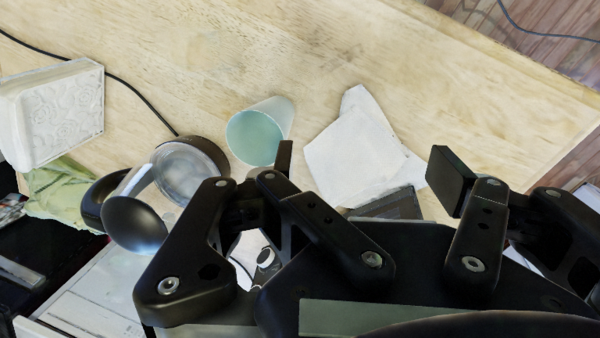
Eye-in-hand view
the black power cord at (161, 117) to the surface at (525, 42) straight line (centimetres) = 133.6
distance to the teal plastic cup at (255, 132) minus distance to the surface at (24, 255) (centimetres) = -91.4
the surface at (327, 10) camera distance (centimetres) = 43.4
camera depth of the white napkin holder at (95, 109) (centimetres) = 57.9
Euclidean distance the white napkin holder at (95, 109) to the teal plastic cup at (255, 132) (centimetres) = 34.2
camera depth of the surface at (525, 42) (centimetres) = 114.6
